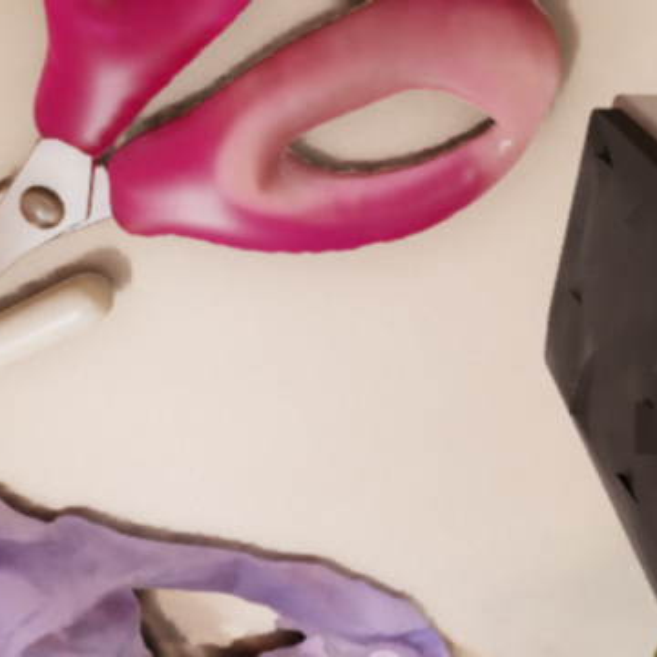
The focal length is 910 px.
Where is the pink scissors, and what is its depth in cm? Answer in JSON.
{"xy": [515, 55], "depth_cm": 13.5}
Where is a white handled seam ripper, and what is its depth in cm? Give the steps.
Position in the image: (28, 334)
Edge pixels: (18, 304), (40, 348)
Apparent span = √((40 − 18)² + (348 − 304)²) = 49 px
Real span ≈ 1.0 cm
Depth = focal length × real span ÷ apparent span = 910 × 1.0 ÷ 49 = 18.6 cm
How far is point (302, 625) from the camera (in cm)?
24.1
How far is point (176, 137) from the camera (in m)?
0.16
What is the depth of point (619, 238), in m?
0.07
